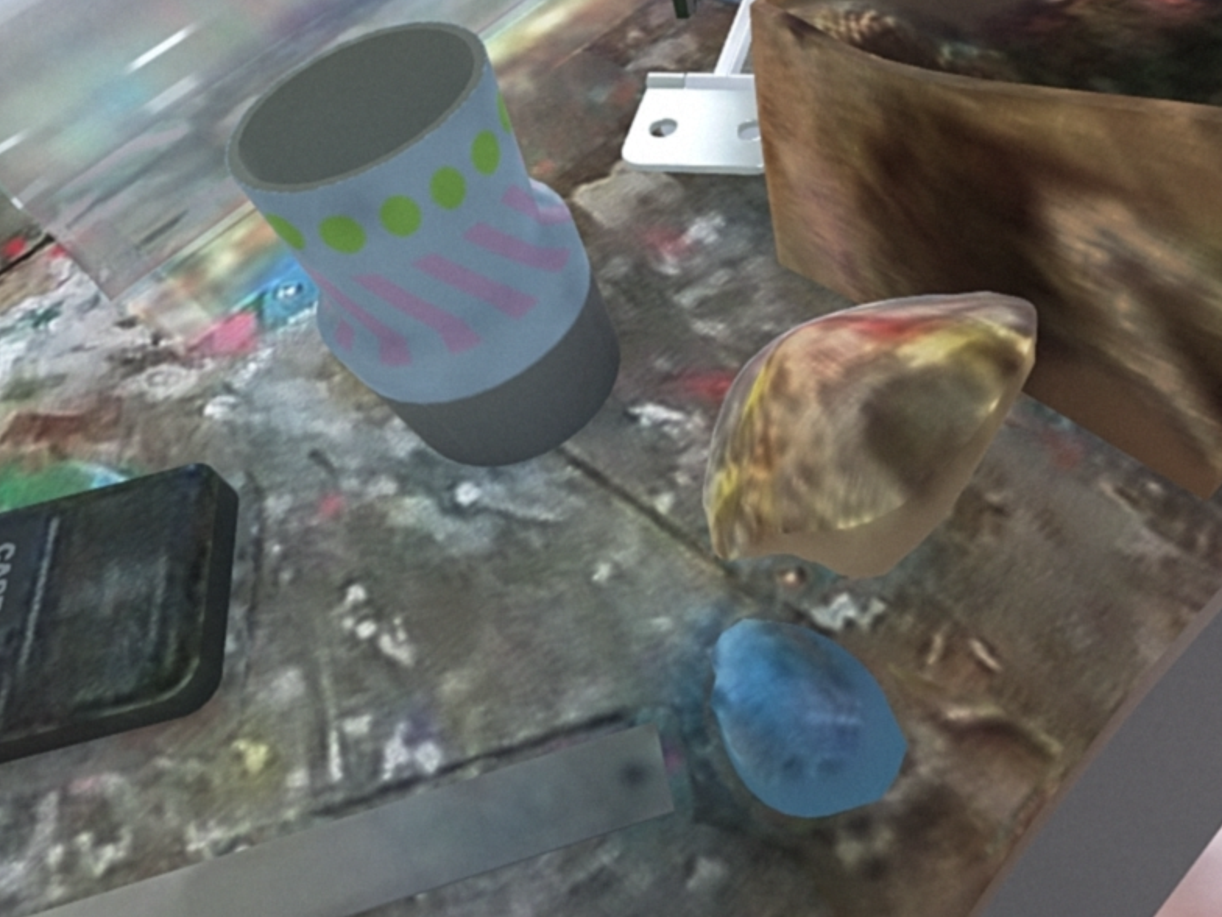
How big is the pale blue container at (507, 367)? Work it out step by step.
Physical span ~ 12.3 cm
Edges: (326, 50), (535, 456)
Apparent span = sqrt((535 - 326)**2 + (456 - 50)**2) = 457 px
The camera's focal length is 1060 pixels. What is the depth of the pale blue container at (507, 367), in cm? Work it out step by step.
Distance from the camera = focal length * physical span / apparent span = 1060 * 12.3 / 457 = 28.5 cm
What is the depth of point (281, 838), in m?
0.27
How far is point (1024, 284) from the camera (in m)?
0.27
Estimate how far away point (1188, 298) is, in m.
0.24
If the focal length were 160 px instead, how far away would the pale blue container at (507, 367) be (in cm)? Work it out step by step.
Distance from the camera = focal length * physical span / apparent span = 160 * 12.3 / 457 = 4.3 cm
